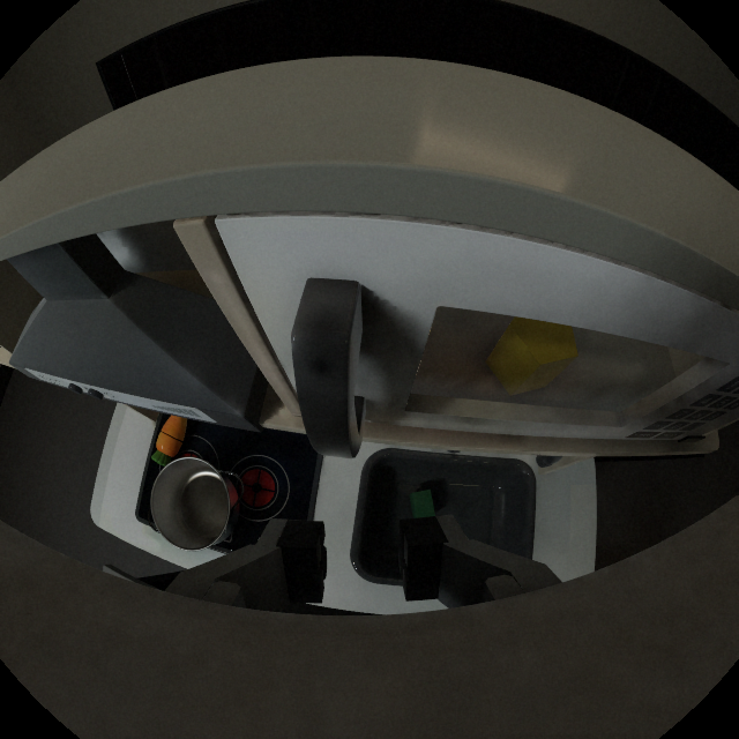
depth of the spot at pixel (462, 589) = 2.3 in.
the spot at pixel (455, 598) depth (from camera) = 2.4 in.
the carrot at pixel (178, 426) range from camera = 15.6 in.
